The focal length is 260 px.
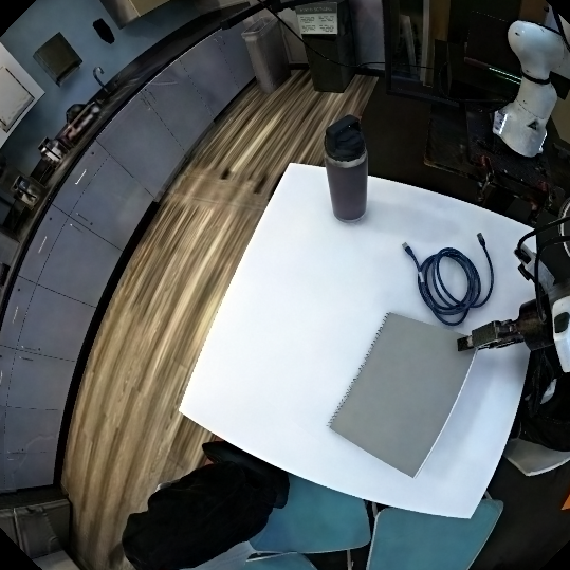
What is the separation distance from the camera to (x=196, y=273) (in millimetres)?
1559

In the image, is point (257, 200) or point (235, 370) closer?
point (235, 370)

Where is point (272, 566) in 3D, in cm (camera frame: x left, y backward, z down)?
(5.4, -54.4, 100.5)

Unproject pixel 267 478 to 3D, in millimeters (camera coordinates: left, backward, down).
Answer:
(50, -559, 510)

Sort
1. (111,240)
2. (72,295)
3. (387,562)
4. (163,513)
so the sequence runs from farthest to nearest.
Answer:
(111,240), (72,295), (387,562), (163,513)

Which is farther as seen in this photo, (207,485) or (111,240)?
(111,240)

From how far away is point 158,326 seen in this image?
150.8cm

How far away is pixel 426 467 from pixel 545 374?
1.087ft

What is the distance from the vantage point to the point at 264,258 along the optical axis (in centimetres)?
64.0

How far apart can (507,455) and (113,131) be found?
92.45 inches

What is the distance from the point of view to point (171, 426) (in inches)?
50.17

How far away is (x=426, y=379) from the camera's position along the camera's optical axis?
40.2 centimetres

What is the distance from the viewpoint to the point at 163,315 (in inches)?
59.95

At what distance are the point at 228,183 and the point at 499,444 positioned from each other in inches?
77.25

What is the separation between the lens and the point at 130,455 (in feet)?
4.15

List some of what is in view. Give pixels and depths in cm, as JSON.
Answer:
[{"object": "dark purple water bottle", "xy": [349, 186], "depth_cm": 48.1}, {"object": "notebook", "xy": [391, 388], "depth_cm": 43.5}, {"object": "blue coiled cable", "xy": [470, 305], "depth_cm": 46.1}, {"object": "black backpack", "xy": [197, 532], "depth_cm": 38.4}]

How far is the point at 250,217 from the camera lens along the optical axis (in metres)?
1.59

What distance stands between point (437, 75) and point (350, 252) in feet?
3.08
